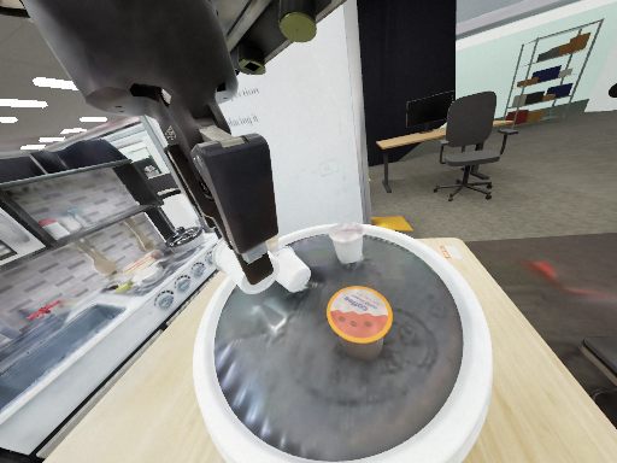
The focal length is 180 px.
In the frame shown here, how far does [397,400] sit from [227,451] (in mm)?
117

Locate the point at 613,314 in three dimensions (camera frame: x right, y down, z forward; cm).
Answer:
(161.2, 43.6, 95.5)

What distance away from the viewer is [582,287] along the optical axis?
3.607ft

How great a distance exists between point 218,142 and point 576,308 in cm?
186.5

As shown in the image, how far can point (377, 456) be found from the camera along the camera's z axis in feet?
0.352

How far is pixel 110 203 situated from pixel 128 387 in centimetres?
66.2

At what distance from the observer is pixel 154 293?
553 mm

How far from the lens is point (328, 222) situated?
1181mm

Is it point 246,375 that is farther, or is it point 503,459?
point 503,459

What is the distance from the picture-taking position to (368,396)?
133mm

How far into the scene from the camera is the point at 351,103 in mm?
862

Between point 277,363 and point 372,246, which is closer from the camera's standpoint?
point 277,363

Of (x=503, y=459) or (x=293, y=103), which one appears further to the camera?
(x=293, y=103)

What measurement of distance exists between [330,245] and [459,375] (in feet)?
0.675

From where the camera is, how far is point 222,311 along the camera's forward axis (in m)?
0.230

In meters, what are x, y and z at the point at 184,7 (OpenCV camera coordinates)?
(-0.050, -0.091, 0.073)

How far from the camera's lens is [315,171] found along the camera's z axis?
40.36 inches
